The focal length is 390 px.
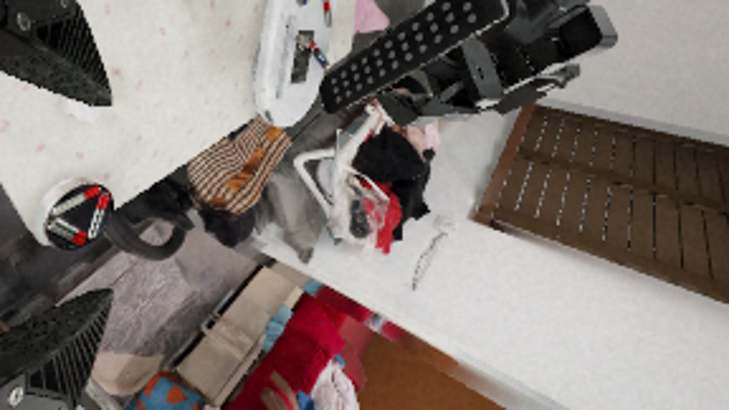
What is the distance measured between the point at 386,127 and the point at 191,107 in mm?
1303

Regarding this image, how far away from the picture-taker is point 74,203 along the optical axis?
294mm

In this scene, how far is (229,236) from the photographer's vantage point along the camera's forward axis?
1.518 metres

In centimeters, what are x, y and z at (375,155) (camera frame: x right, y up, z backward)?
(0.9, 21.5, -163.5)

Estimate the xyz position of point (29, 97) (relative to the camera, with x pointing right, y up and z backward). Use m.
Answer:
(-0.258, 0.081, -0.238)

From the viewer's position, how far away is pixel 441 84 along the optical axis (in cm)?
49.3

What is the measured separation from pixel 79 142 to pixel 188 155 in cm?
14.5

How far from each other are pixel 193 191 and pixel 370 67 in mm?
1073

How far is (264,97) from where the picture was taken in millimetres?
481

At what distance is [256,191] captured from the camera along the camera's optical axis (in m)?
1.370

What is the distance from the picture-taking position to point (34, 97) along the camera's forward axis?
24.2 centimetres

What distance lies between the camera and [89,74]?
0.125 m

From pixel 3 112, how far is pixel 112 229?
76.6 cm

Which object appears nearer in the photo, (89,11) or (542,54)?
(89,11)

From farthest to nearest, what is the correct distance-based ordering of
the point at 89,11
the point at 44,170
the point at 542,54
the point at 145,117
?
the point at 542,54, the point at 145,117, the point at 44,170, the point at 89,11

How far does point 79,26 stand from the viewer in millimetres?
117

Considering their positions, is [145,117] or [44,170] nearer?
[44,170]

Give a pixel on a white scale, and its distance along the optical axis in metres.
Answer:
[277, 77], 0.486 metres
